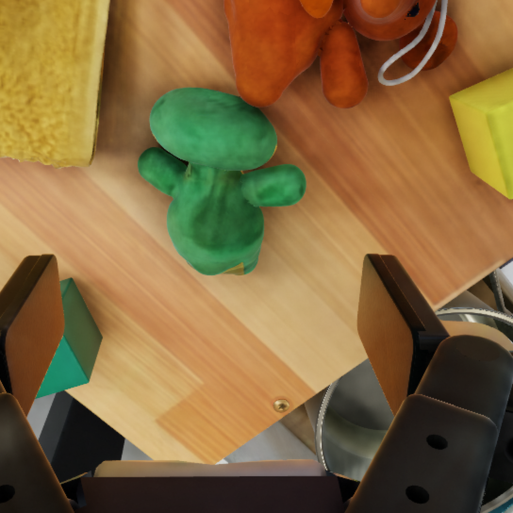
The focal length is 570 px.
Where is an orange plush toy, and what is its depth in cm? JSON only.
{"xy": [287, 23], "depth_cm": 15.6}
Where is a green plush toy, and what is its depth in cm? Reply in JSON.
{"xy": [186, 124], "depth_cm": 17.0}
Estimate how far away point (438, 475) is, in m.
0.064
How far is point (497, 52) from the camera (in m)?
0.186
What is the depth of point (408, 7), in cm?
14.6
